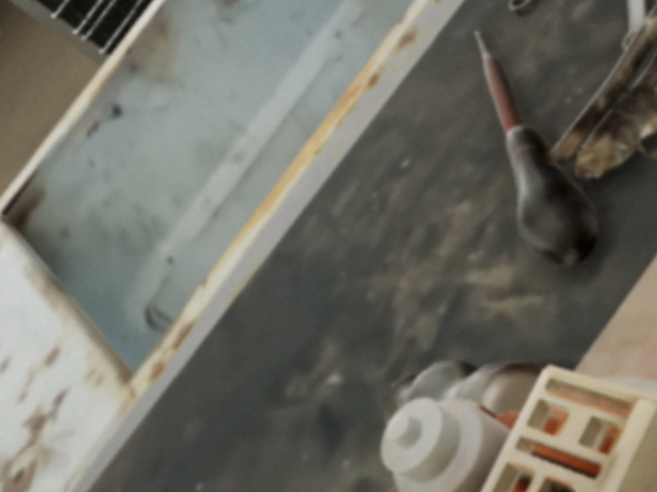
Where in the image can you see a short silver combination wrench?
(636,11)

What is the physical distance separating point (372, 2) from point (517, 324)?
0.67 meters

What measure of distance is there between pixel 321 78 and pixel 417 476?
0.87 metres

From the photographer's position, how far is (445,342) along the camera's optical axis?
0.49m

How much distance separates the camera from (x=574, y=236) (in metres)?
0.44

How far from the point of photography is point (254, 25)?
3.405ft

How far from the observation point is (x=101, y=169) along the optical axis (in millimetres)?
1015

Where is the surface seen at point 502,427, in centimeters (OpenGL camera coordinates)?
(3.7, -3.9, -24.6)

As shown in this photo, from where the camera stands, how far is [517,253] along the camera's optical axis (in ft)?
1.60

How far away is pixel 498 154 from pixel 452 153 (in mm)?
33

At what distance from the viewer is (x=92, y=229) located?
1.03m

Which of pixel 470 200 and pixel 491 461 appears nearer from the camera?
pixel 491 461

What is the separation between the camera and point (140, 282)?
106.1cm

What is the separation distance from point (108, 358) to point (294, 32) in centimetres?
45.1

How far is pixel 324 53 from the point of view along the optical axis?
1076 mm

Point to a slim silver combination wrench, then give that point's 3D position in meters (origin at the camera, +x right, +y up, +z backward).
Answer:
[523,4], at (0.097, 0.121, -0.575)

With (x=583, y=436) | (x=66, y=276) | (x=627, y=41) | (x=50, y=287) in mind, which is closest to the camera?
(x=583, y=436)

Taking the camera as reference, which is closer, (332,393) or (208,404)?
(332,393)

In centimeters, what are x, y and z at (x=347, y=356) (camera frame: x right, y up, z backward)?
(0.9, -5.0, -53.4)
